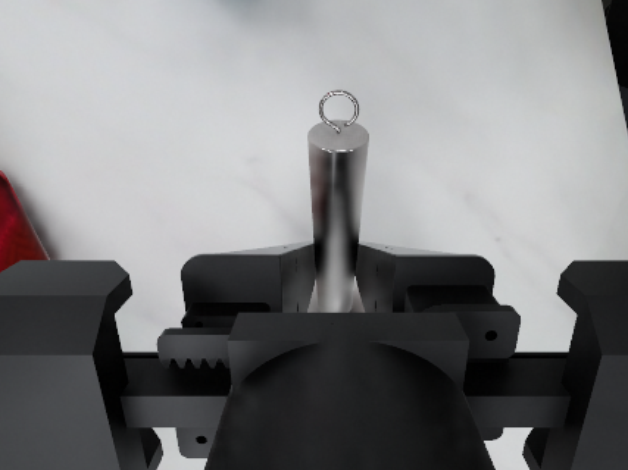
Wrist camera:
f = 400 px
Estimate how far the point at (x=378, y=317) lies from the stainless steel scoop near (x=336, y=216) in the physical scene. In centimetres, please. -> 6.1 cm
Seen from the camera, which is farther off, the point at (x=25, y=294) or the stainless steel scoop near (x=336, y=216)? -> I'd go with the stainless steel scoop near (x=336, y=216).
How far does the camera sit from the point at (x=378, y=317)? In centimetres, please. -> Maybe 8.6 cm.
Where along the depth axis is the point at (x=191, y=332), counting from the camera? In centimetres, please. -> That's 10.2 cm.
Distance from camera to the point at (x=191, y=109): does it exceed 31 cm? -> no
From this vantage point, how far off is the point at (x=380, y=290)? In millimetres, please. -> Depth: 131 mm.
